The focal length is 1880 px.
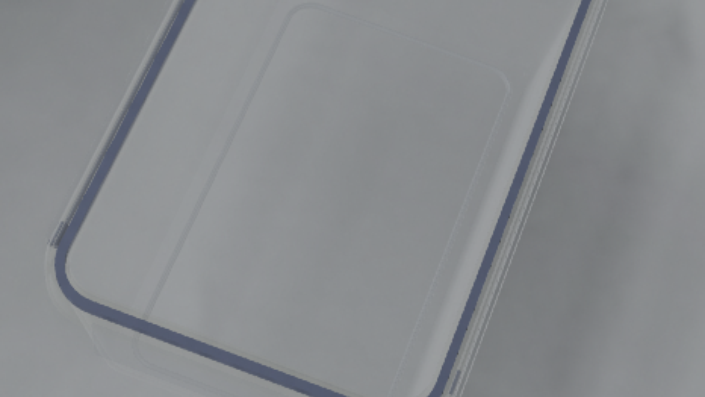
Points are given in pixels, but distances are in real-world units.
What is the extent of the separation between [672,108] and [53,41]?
235mm

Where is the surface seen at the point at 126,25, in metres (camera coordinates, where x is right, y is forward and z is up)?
(-0.085, 0.713, 0.065)

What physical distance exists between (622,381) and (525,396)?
0.035 m

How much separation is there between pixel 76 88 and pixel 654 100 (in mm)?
218

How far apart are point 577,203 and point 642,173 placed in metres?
0.029

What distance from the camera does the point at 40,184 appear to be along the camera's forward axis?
0.678 meters

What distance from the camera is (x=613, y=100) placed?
0.712m

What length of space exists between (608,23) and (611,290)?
11.5 cm

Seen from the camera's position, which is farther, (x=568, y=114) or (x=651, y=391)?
(x=568, y=114)

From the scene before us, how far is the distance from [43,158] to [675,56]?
0.243m

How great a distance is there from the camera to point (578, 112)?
709mm

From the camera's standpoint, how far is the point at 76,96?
697 mm

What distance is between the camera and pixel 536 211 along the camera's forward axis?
687 millimetres

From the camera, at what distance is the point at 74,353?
2.127 ft

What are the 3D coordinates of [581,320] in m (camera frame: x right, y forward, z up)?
(0.081, 0.668, -0.043)

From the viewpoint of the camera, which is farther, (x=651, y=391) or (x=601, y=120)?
(x=601, y=120)

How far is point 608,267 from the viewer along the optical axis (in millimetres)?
679

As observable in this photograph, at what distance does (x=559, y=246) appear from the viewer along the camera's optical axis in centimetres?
68.1

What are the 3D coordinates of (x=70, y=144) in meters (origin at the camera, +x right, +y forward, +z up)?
(-0.103, 0.687, 0.020)

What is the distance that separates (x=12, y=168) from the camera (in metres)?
0.680
